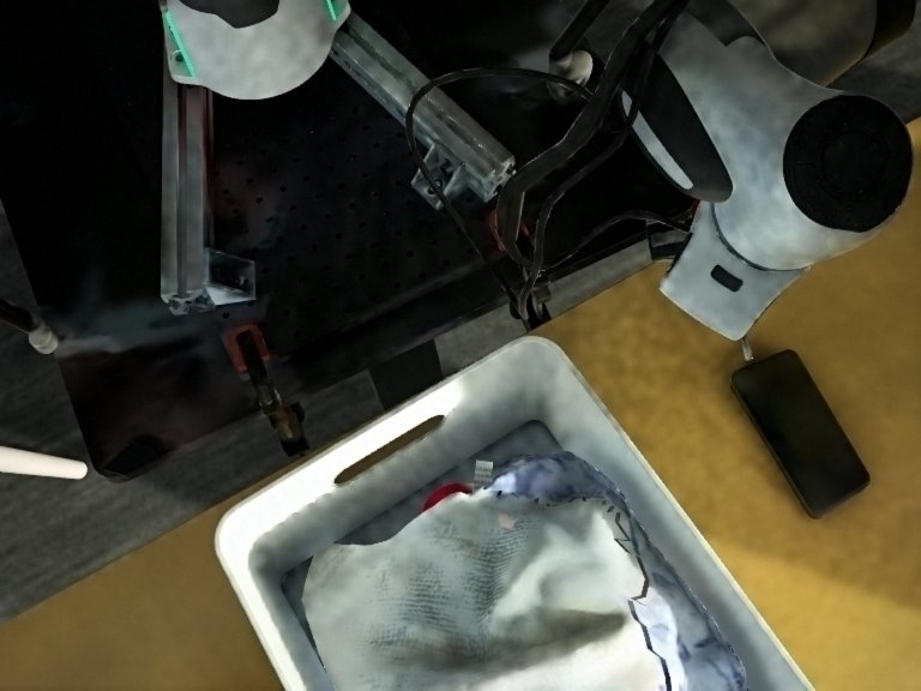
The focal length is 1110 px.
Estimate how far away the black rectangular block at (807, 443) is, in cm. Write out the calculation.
Actual size ≈ 13.9 cm
Endpoints: (758, 361), (843, 503)
Size in pixels = √((843 - 758)² + (503 - 361)²) = 165 px
Depth = focal length · actual size / size in pixels = 1110 · 13.9 / 165 = 93.5 cm
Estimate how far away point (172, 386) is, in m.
1.005
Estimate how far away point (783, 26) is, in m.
0.598
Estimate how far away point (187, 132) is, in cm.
106.4
